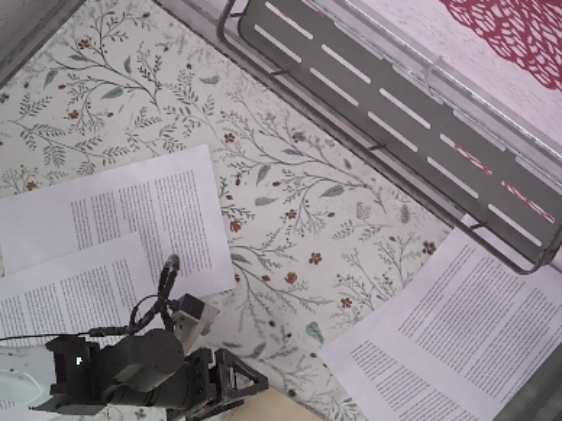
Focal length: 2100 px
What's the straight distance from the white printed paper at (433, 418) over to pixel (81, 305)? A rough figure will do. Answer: About 0.5 meters
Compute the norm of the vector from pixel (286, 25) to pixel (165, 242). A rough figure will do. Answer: About 0.4 meters
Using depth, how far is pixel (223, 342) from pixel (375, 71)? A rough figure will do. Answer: About 0.5 meters
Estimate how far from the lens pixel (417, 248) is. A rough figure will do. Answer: About 2.6 meters
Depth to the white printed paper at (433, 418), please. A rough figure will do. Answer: About 2.6 meters
